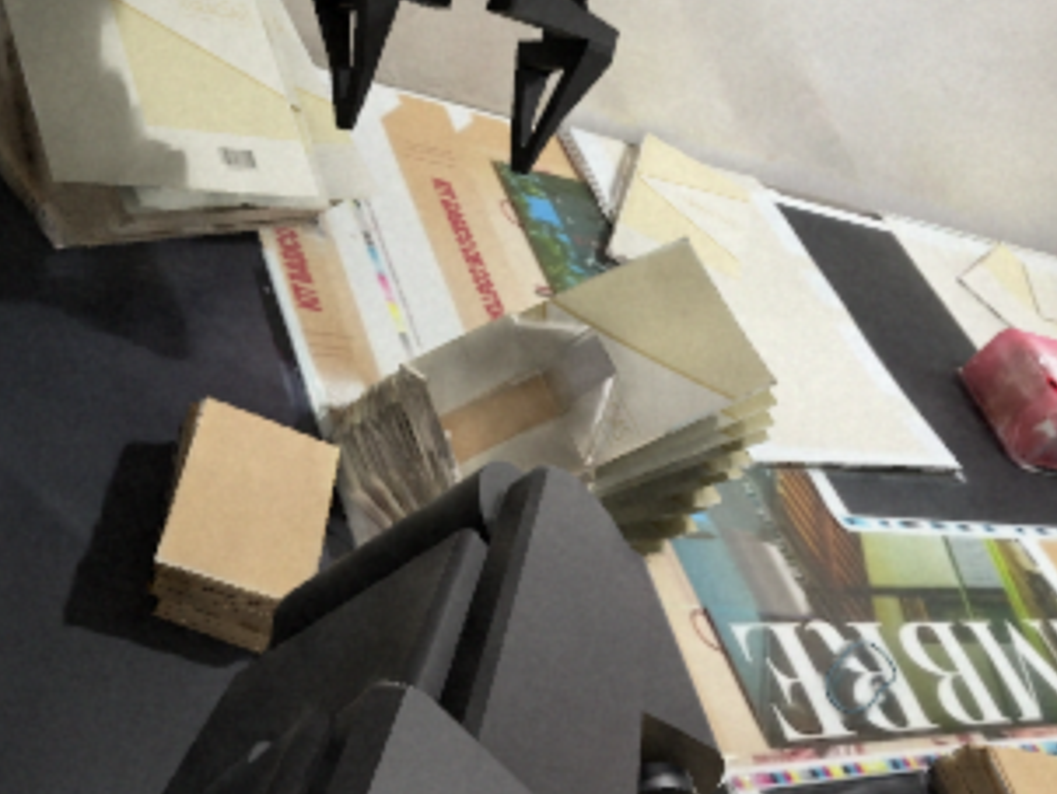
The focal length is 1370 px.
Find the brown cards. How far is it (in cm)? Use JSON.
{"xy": [250, 477], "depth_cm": 64.3}
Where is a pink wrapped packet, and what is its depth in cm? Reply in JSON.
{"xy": [1030, 372], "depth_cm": 118.1}
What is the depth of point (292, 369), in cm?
77.2
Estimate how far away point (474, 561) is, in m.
0.26
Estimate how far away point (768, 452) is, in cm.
96.2
